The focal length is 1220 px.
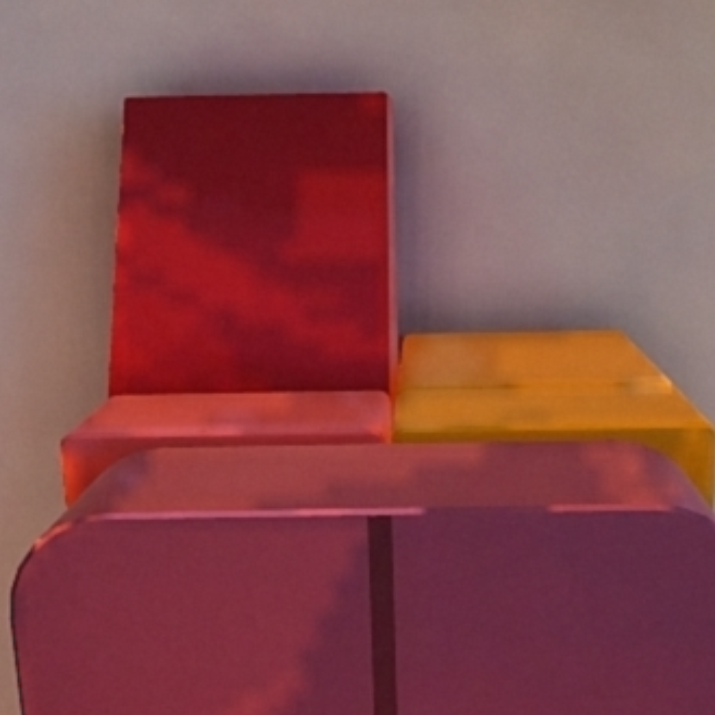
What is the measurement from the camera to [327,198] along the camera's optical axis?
141mm

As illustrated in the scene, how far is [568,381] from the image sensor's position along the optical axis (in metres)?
0.134

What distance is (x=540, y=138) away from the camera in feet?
0.538

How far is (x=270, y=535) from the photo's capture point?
95 mm

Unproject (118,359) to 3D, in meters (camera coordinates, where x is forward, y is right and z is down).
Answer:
(0.136, -0.026, 0.000)

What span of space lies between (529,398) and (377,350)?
18mm

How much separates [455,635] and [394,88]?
90 mm

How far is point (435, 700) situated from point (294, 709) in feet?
0.038

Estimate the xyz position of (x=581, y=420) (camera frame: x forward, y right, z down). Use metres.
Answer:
(0.116, 0.021, 0.006)

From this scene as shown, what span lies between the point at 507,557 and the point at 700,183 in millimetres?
87

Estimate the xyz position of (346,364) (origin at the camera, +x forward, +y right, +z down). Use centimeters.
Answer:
(13.4, -0.1, 0.1)

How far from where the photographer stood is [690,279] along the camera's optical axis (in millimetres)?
166

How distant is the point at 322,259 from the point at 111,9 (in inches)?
2.01

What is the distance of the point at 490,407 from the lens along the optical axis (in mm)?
122

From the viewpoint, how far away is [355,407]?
0.124 metres

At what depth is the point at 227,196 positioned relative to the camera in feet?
0.465

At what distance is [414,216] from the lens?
16.7cm
